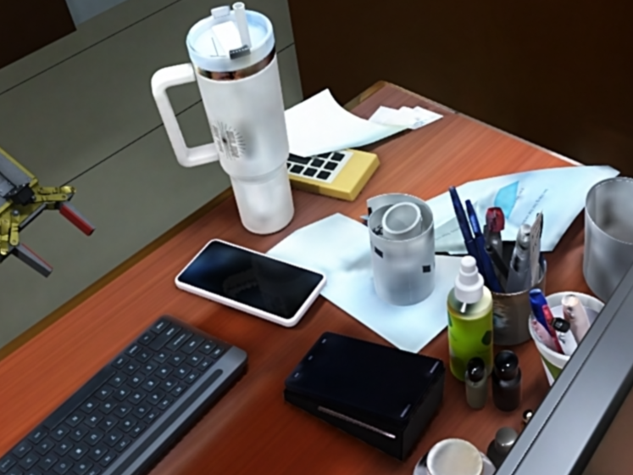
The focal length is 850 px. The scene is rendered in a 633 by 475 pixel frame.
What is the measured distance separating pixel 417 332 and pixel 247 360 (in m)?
0.179

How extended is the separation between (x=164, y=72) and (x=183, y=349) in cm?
29.3

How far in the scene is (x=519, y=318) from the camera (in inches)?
33.01

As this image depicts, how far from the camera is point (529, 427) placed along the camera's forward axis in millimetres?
360

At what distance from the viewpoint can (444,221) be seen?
1016 millimetres

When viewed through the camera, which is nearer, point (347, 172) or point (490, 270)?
point (490, 270)

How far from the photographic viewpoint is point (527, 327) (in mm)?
854

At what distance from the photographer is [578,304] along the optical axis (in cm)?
70.7

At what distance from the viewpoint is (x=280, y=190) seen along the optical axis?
1014mm

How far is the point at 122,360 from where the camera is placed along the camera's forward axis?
0.928 meters

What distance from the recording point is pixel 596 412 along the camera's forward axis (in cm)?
36.1

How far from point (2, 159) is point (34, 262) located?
0.533 feet

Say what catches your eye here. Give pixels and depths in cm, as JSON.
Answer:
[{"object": "monitor", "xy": [602, 449], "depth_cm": 37.0}, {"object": "white paper", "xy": [320, 121], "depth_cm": 118.0}, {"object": "black rectangular box", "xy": [376, 414], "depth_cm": 77.5}, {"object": "smartphone", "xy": [276, 301], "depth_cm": 95.2}]

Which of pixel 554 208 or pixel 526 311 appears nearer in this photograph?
pixel 526 311

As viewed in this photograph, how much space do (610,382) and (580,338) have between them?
366mm

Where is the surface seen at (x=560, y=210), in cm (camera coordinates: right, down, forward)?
(29.3, -3.1, 99.9)

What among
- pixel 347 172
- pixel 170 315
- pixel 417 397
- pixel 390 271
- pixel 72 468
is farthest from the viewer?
pixel 347 172

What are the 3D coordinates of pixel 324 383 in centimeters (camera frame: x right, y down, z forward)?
(0.8, 14.0, 82.9)
